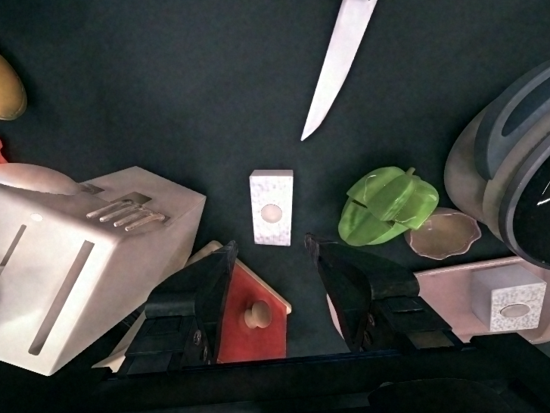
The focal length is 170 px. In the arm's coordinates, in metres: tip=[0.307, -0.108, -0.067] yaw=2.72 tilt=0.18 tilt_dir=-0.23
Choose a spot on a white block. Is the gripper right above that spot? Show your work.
White block: at (278, 205)
Where the gripper would land: (272, 230)
Offset right in the picture ≈ 0.007 m
Offset up in the picture ≈ 0.027 m
Picture right, in the arm's axes = (cos(yaw), sin(yaw)) = (cos(2.72), sin(2.72)) = (-0.912, 0.409)
Picture up, in the arm's axes = (-sin(yaw), cos(yaw)) = (-0.409, -0.912)
Move = offset right · picture right + offset up · picture up = 0.007 · (-0.912, 0.409) + 0.027 · (-0.409, -0.912) = (-0.017, -0.022) m
Goal = tip + move = (0.307, -0.108) + (-0.017, -0.022) = (0.290, -0.130) m
Length of the move = √((-0.017)² + (-0.022)²) = 0.028 m
Lined up (within 0.02 m)? 0.028 ≥ 0.02, so no
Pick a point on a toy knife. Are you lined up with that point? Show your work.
Toy knife: at (348, 44)
Where the gripper would land: (272, 230)
Offset right in the picture ≈ 0.051 m
Offset up in the picture ≈ 0.133 m
Picture right, in the arm's axes = (cos(yaw), sin(yaw)) = (cos(2.72), sin(2.72)) = (-0.912, 0.409)
Picture up, in the arm's axes = (-sin(yaw), cos(yaw)) = (-0.409, -0.912)
Move = offset right · picture right + offset up · picture up = 0.051 · (-0.912, 0.409) + 0.133 · (-0.409, -0.912) = (-0.101, -0.100) m
Goal = tip + move = (0.307, -0.108) + (-0.101, -0.100) = (0.206, -0.208) m
Length of the move = √((-0.101)² + (-0.100)²) = 0.142 m
Lined up (within 0.02 m)? 0.142 ≥ 0.02, so no
